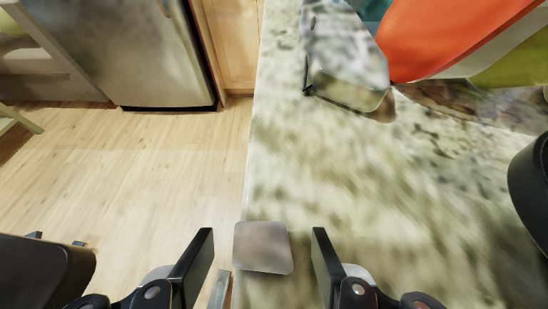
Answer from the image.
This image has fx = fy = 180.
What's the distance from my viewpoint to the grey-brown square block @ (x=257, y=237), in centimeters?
11.1

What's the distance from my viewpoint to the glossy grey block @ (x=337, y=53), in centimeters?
20.3

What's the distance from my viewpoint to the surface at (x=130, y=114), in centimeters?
141.6

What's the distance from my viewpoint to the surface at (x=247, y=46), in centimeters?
115.9

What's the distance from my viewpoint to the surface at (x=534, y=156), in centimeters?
7.2

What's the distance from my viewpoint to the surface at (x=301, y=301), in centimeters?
10.6

